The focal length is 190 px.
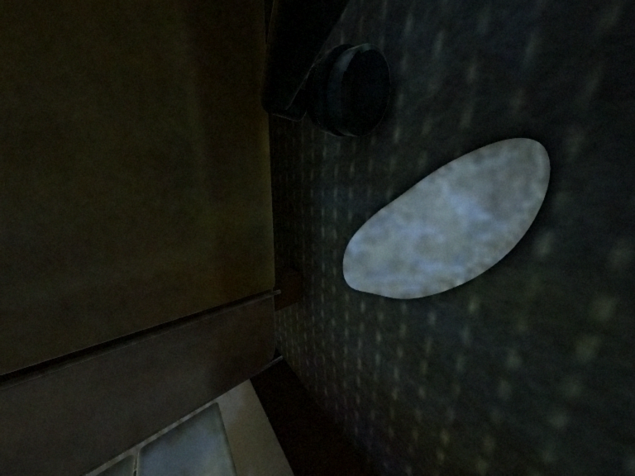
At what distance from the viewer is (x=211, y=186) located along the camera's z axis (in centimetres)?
16.8

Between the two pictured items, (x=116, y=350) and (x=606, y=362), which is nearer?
(x=606, y=362)

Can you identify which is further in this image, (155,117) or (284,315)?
(284,315)

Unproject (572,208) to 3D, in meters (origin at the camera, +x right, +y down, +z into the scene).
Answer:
(0.140, -0.016, 0.103)

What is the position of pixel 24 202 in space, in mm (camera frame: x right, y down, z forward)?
(-172, -21, 110)

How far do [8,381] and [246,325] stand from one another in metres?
0.15

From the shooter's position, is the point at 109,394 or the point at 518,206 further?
the point at 109,394

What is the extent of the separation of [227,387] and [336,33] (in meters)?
0.42

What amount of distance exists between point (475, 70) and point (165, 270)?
275mm

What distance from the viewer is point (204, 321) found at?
0.620ft

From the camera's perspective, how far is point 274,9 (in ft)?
0.31

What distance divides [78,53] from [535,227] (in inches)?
11.60

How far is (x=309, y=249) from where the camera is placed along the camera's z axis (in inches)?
11.98

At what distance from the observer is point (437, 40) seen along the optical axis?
5.47 inches

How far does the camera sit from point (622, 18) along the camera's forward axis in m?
0.09

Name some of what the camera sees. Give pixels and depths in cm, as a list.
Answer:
- black office chair (336,98): 14.5 cm

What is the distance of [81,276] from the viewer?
12.9 centimetres

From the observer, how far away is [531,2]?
10.4 cm
